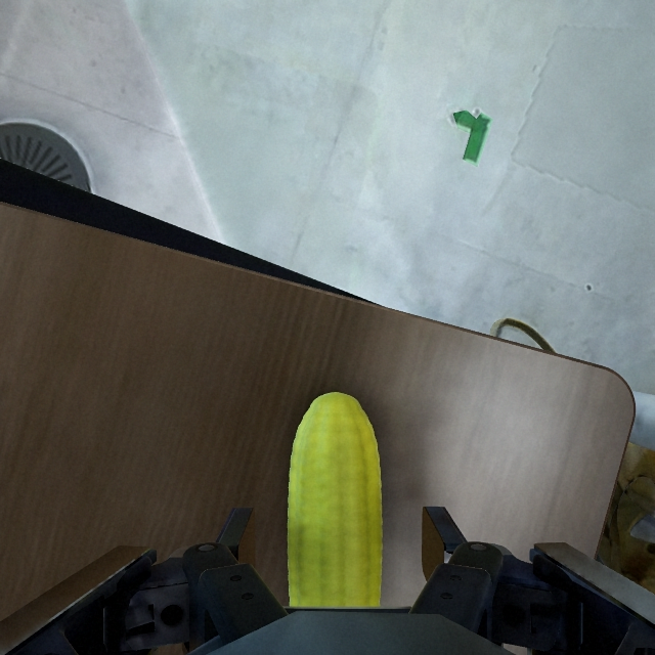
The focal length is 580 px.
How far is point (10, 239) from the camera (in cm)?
21.8
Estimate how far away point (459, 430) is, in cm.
21.9
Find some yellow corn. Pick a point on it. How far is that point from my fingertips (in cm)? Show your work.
Where the fingertips would meet: pixel (338, 534), depth ≈ 20.0 cm
Yellow corn: pixel (336, 500), depth ≈ 18.7 cm
Forward = object depth - fingertip depth = 18.7 - 20.0 = -1.3 cm
Right of the fingertips ≈ -0.1 cm
Down from the fingertips ≈ -1.5 cm
Total distance = √(forward² + right² + down²) = √((-1.3)² + (-0.1)² + (-1.5)²) = 2.0 cm
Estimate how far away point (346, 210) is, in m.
0.92
